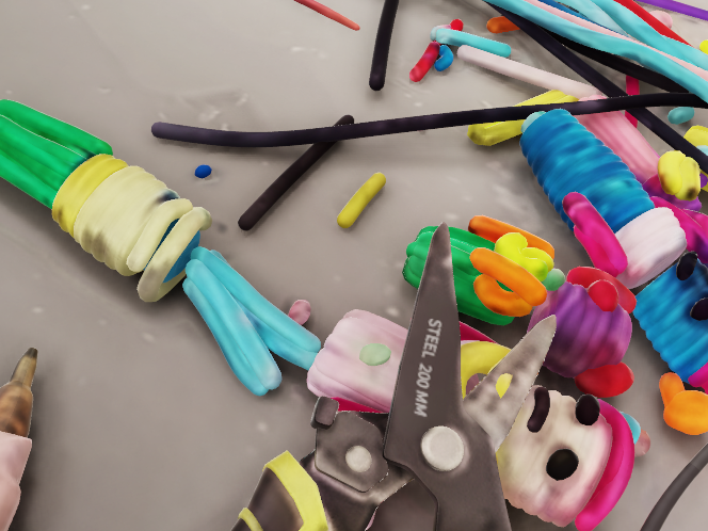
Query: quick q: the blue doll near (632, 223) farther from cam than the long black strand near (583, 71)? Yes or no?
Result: no
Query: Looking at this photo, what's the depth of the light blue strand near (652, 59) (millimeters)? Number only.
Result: 367
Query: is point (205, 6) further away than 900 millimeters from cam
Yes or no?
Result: no
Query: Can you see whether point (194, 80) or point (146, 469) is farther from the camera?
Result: point (194, 80)
